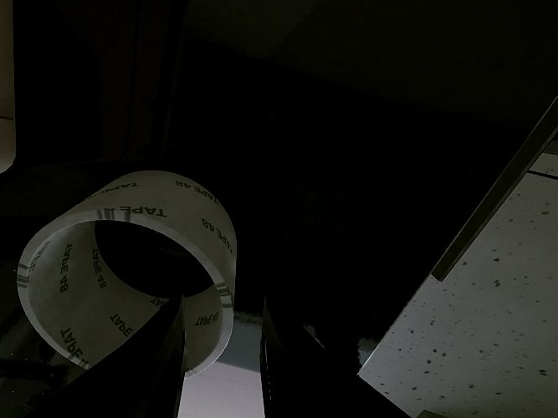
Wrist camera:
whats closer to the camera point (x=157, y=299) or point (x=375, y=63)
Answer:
point (x=375, y=63)
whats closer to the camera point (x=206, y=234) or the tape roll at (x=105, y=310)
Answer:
point (x=206, y=234)
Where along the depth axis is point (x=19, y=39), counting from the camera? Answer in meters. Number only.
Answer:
0.078
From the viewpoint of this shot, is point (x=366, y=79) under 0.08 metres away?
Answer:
nope
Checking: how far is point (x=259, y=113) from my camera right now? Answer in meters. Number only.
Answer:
0.105
